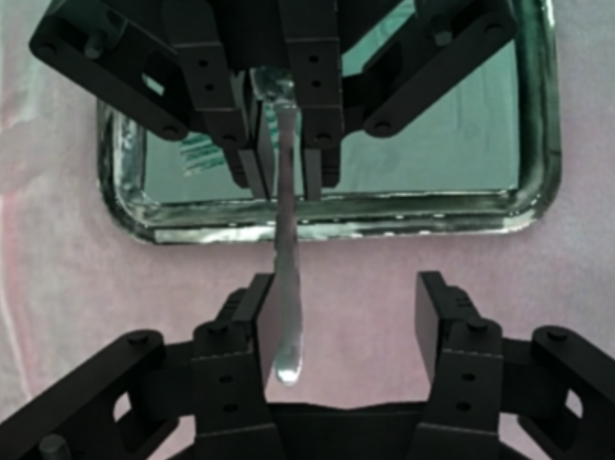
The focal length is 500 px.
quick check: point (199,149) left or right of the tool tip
left
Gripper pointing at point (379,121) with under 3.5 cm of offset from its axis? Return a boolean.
false
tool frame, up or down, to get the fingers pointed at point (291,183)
up
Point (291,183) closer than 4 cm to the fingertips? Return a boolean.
false
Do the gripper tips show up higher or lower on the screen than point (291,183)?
lower
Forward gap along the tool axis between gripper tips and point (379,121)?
0.9 cm
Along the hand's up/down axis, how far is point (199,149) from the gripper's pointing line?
3.6 cm up
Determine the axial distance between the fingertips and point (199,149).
12.6 cm
